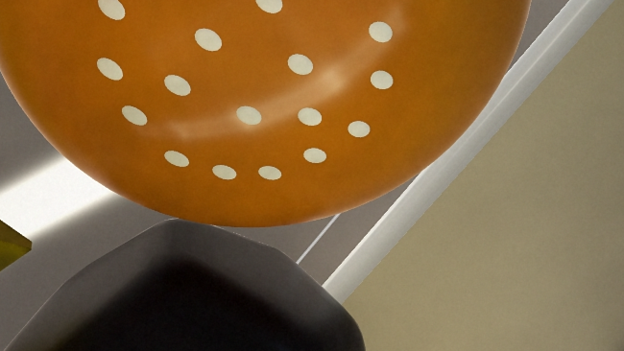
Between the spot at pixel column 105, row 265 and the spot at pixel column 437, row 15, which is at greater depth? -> The spot at pixel column 105, row 265 lies farther out.
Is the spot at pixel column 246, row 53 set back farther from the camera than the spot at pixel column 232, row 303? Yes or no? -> no
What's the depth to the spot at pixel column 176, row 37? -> That's 4.1 inches.
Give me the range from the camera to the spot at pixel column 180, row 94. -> Depth: 4.2 inches.
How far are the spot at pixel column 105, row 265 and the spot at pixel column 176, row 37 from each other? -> They're about 2.2 inches apart.
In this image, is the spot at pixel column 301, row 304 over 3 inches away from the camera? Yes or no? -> yes
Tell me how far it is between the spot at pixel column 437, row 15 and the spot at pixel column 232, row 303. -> About 2.0 inches, straight-line.
